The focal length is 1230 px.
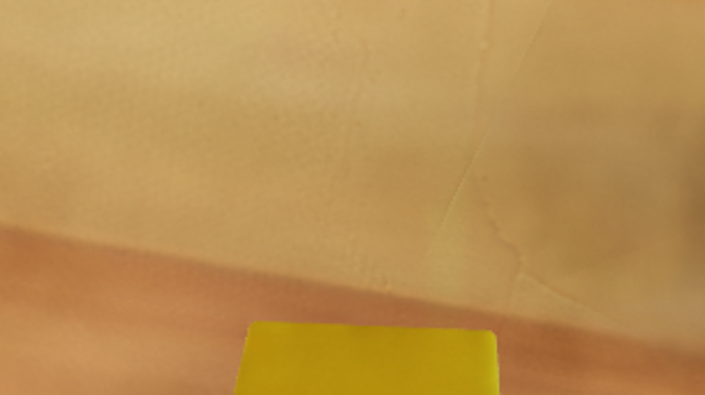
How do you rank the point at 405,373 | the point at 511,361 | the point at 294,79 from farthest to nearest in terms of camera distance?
1. the point at 511,361
2. the point at 294,79
3. the point at 405,373

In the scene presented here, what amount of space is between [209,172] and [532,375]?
6.5 centimetres

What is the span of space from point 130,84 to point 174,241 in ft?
0.091

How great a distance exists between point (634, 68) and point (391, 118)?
3.6 centimetres

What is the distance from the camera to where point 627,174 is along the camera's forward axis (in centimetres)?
18.6

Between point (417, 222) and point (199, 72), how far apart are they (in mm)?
41

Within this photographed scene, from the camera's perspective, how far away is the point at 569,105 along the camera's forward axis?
180 mm

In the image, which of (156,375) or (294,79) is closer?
(294,79)

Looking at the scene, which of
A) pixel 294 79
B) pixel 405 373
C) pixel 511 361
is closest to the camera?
pixel 405 373

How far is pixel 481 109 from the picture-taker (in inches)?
7.16

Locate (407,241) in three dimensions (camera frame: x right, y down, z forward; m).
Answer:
(0.009, 0.007, 0.195)

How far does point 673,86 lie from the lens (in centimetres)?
17.8

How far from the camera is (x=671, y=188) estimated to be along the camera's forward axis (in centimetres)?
18.7

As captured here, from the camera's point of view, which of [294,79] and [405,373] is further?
[294,79]

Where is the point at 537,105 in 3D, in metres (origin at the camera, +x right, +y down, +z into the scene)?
(0.027, -0.014, 0.181)

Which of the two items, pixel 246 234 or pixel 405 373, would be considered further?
pixel 246 234

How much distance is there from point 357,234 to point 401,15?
38mm

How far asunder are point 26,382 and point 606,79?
0.363ft

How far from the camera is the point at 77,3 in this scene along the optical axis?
17.7 cm

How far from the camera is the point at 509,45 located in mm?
176

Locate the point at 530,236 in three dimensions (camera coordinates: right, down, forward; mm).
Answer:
(28, 6, 193)

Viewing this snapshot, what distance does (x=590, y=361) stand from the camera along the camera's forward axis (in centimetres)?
20.5

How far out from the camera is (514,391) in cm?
21.0
